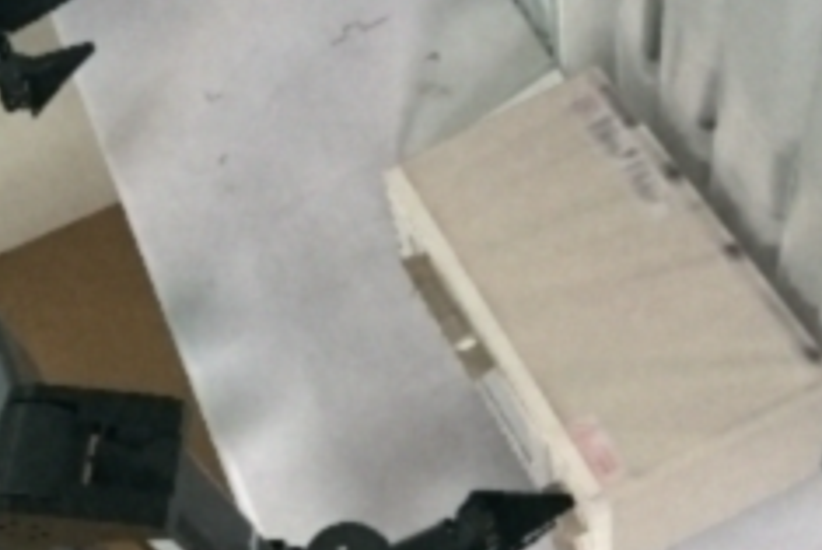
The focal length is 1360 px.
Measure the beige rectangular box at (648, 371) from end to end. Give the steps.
Real span: about 38.5 cm
Edge pixels: (507, 108), (727, 518)
Span in pixels = sqrt((727 - 507)^2 + (518 - 108)^2) = 465 px
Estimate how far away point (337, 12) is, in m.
1.54
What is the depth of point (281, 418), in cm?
130.2
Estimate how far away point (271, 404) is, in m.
1.31
